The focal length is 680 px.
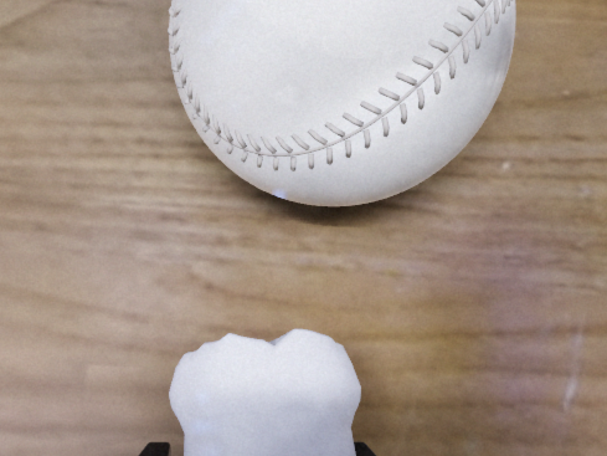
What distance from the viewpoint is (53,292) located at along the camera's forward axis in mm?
164

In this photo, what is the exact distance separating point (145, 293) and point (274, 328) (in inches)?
1.31

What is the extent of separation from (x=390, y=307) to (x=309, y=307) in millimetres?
20

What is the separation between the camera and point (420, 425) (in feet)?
0.531

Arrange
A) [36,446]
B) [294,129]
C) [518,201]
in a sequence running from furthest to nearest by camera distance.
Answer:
[518,201] > [36,446] > [294,129]

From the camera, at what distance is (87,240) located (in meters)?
0.170

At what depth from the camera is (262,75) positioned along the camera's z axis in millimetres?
125

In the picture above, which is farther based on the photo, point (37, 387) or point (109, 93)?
point (109, 93)

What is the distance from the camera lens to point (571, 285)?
0.179m

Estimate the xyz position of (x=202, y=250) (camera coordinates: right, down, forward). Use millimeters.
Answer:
(-26, 6, 172)

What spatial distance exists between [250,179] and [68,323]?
5.8 cm

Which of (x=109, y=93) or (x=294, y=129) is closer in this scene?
(x=294, y=129)

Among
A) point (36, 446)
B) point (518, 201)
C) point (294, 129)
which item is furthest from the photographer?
point (518, 201)

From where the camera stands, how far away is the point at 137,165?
0.179 meters

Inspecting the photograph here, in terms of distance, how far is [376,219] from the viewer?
18.1 cm

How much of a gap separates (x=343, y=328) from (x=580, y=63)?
0.104 metres

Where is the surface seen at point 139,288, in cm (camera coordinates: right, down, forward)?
(-4.1, 1.5, 16.7)

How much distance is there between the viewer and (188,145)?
0.601 ft

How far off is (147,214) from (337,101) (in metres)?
0.071

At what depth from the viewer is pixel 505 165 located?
0.190 meters

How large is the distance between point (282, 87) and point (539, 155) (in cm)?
9.5

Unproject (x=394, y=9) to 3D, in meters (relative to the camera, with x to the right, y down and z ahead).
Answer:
(0.015, -0.037, 0.120)

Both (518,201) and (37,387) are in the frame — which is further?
(518,201)
